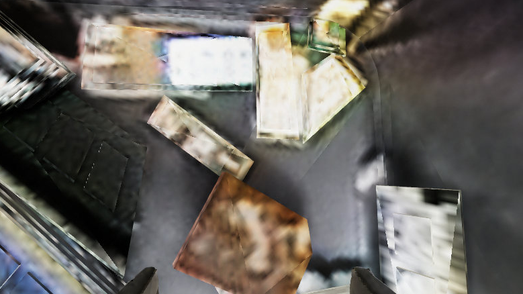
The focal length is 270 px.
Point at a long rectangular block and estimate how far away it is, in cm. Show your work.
Position in the image: (119, 47)
Endpoints: (84, 55), (252, 61)
Span in pixels = √((252 − 84)² + (61 − 55)²) = 168 px
Actual span ≈ 6.8 cm
Distance = focal length × actual span / span in pixels = 270 × 6.8 / 168 = 10.9 cm
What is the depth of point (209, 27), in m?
0.114
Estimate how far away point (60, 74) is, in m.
0.091
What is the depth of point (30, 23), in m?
0.106
